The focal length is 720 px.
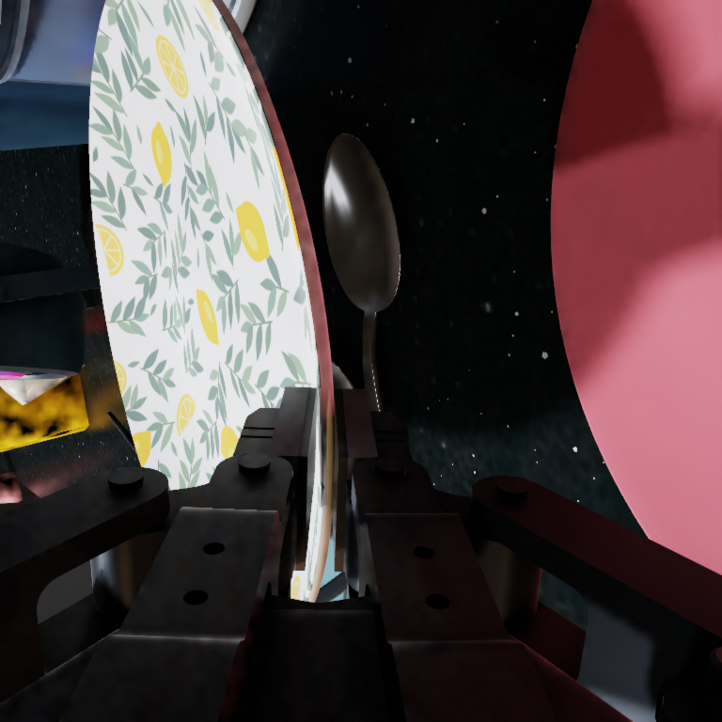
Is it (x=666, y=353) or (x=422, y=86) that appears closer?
(x=666, y=353)

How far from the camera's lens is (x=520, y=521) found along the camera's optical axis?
3.96 inches

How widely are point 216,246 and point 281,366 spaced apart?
0.050 meters

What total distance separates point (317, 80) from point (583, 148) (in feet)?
0.480

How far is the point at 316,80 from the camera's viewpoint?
11.29 inches

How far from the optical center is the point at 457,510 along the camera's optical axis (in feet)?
0.369

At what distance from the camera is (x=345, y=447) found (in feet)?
0.406

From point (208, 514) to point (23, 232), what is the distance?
0.748m

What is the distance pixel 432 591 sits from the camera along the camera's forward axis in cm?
7.6

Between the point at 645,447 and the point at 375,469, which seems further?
the point at 645,447

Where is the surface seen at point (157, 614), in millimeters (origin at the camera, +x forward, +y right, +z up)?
(71, -20, -25)

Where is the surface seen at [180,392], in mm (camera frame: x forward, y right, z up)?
(277, -69, -12)

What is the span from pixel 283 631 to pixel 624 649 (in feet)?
0.140

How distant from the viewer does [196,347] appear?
0.252 meters

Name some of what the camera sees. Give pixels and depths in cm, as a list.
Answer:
- silver spoon (350, 202): 27.7 cm

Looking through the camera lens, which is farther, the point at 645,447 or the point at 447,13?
the point at 447,13

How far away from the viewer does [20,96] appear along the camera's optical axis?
383 millimetres

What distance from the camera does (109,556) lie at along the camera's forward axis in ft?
0.337
